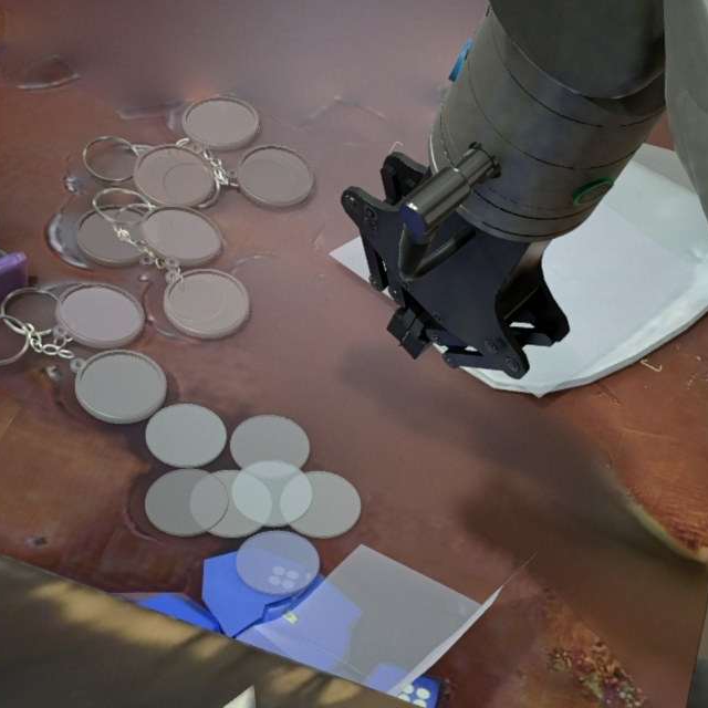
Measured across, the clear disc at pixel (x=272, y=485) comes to 0.037 m.
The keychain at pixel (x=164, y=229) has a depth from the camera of 0.873 m.
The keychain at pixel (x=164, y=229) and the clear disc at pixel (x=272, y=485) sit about 0.165 m from each other.
